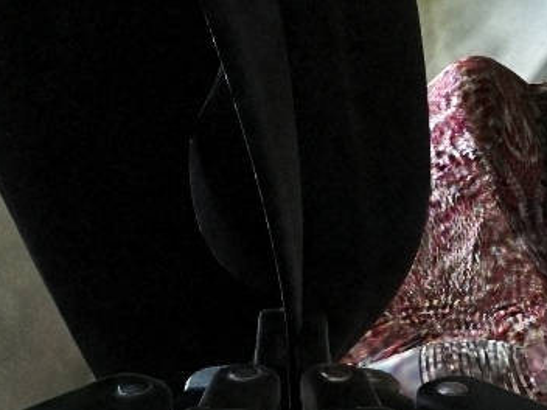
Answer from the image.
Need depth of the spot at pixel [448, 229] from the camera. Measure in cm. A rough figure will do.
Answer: 54 cm.
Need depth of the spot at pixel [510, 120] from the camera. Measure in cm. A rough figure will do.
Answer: 54 cm.
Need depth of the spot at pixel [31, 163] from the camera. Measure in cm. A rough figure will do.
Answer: 33 cm.
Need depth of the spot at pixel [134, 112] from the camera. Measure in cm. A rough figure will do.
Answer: 33 cm.
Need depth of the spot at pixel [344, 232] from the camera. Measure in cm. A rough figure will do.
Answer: 21 cm.
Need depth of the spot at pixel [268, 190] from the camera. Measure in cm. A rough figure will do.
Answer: 14 cm.
